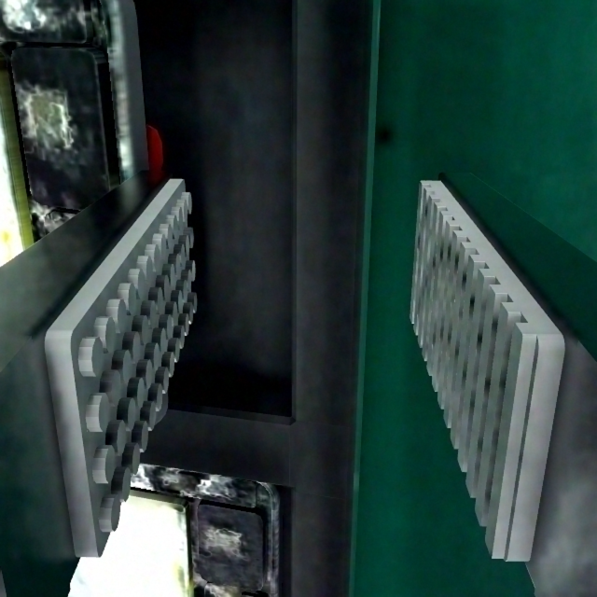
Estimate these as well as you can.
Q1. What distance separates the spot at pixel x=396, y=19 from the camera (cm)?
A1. 13.7

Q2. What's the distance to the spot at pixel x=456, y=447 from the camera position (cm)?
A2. 7.6

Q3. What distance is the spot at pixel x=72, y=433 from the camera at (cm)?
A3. 5.5

